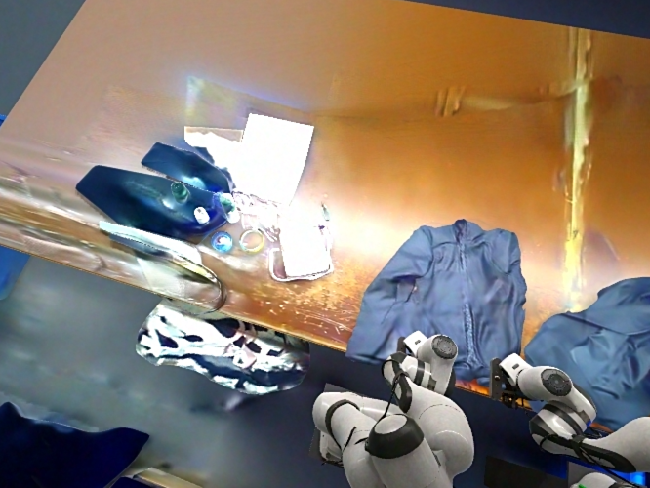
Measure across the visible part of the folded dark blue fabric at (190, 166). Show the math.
True size ~ 14.0 cm
Edges: (184, 182), (196, 153)
Size in the image = sqrt((196 - 184)**2 + (182 - 153)**2) = 31 px
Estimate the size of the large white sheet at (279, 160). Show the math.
True size ~ 30.2 cm
Edges: (240, 150), (303, 166)
Size in the image = sqrt((303 - 240)**2 + (166 - 150)**2) = 65 px
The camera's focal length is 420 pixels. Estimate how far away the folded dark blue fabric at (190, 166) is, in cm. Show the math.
Depth = focal length * true size / size in the image = 420 * 14.0 / 31 = 189.7 cm
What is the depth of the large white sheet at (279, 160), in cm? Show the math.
Depth = focal length * true size / size in the image = 420 * 30.2 / 65 = 195.1 cm
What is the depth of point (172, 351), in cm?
176.2
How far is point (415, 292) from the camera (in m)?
1.61
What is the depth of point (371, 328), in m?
1.57
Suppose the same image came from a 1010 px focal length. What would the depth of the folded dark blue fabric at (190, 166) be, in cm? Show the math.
Depth = focal length * true size / size in the image = 1010 * 14.0 / 31 = 456.1 cm
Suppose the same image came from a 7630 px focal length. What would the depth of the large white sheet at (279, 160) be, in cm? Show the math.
Depth = focal length * true size / size in the image = 7630 * 30.2 / 65 = 3545.0 cm
